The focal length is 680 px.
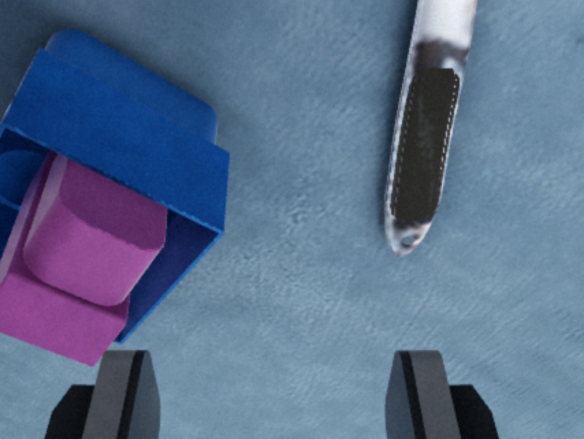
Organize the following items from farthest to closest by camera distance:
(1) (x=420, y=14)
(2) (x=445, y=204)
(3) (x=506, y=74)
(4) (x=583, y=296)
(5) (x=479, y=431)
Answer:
(4) (x=583, y=296)
(2) (x=445, y=204)
(3) (x=506, y=74)
(1) (x=420, y=14)
(5) (x=479, y=431)

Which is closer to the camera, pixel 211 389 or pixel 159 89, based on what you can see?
pixel 159 89

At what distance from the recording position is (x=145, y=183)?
0.583 feet

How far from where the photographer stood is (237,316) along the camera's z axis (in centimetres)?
30.0

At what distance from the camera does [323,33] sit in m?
0.209

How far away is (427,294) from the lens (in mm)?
292

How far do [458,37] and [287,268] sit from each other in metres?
0.119

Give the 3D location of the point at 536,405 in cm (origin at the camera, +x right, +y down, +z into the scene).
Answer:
(12.6, 9.6, 35.2)

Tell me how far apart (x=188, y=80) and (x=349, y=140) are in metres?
0.058

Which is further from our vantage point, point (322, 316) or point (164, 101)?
point (322, 316)

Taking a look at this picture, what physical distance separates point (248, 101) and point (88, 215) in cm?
8.5

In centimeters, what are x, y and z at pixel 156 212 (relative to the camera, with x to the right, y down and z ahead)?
(-3.5, -0.2, 17.5)

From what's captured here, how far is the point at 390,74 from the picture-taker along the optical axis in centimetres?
21.9

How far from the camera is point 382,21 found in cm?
20.6

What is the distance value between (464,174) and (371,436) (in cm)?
18.6

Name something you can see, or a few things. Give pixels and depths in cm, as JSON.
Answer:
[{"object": "pink block", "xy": [60, 265], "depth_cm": 15.9}]

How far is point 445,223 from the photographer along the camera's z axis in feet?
0.864

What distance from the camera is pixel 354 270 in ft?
0.921
